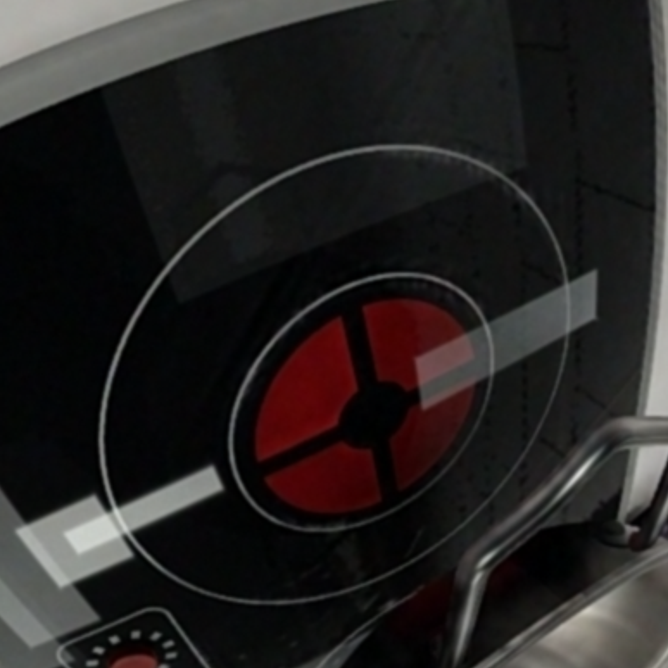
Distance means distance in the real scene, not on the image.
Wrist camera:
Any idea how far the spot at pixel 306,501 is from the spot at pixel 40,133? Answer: 0.089 m.
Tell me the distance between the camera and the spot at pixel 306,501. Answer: 0.130 m.
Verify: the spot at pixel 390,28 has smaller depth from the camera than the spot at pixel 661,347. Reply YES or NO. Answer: YES.
